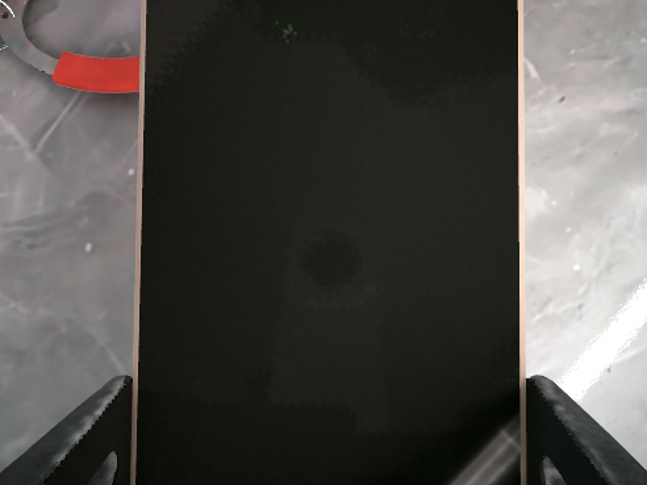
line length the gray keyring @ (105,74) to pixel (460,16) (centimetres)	17.7
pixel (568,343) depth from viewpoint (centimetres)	21.0
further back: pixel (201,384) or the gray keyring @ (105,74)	gray keyring @ (105,74)
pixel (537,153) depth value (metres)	0.222
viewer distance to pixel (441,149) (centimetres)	9.6
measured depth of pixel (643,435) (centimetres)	20.4
